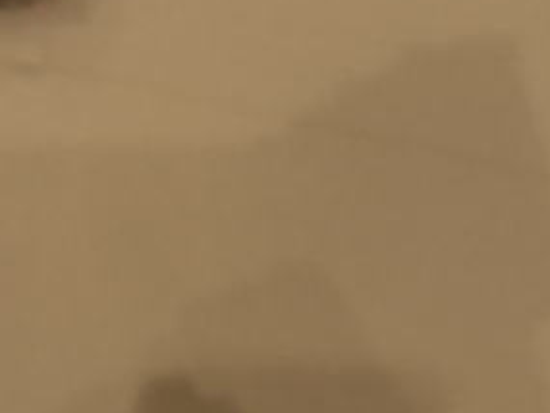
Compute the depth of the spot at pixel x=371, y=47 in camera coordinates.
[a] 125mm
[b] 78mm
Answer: a
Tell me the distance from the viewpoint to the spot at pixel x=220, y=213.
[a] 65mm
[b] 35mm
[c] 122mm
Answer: c
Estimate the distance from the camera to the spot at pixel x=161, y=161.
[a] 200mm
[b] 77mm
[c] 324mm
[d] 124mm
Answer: d
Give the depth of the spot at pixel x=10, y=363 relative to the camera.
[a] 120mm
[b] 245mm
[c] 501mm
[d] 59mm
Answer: a
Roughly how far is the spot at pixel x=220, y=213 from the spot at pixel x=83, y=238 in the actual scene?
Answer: 14mm
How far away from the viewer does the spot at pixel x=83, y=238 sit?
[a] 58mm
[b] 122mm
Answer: b
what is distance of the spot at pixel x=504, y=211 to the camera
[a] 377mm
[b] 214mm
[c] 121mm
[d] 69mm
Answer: c
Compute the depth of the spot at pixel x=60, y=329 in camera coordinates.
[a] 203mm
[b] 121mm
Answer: b
